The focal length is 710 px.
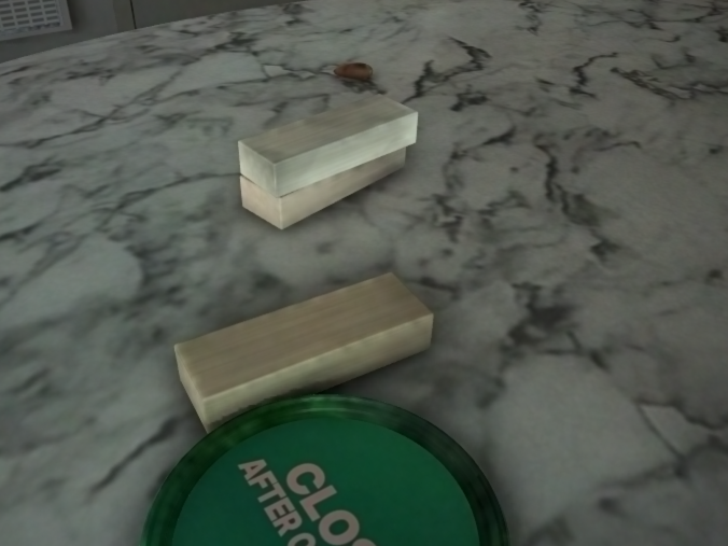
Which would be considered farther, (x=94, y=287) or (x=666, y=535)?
(x=94, y=287)

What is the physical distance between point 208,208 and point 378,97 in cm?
8.9

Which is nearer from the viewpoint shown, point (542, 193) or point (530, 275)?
point (530, 275)

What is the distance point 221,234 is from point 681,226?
0.185m

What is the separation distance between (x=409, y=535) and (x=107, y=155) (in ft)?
0.771

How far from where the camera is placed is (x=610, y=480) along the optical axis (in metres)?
0.189

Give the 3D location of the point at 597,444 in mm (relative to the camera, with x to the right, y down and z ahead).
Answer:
(65, 48, 199)

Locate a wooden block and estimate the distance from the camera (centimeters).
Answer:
(280, 367), 19.8 centimeters

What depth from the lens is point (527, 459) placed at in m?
0.194

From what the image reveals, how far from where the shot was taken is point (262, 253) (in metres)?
0.267

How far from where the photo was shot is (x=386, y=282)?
9.05 inches

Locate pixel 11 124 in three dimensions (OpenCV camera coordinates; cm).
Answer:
(-17.6, -7.4, 35.0)

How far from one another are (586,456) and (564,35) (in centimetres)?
35.7

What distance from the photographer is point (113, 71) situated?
1.337 feet

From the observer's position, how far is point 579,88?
0.402 metres

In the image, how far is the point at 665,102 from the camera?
38.9 centimetres

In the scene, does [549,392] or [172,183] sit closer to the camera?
[549,392]

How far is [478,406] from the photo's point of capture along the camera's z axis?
209 mm
